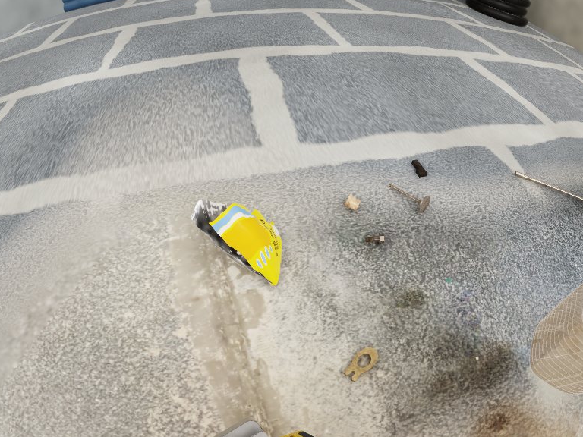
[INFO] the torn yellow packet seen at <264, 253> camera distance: 45.0 cm
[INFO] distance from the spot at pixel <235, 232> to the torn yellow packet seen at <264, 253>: 5.1 cm
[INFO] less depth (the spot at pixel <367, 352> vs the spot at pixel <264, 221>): the spot at pixel <367, 352>
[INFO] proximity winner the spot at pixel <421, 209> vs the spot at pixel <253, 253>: the spot at pixel <253, 253>
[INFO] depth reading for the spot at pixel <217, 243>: 46.5 cm
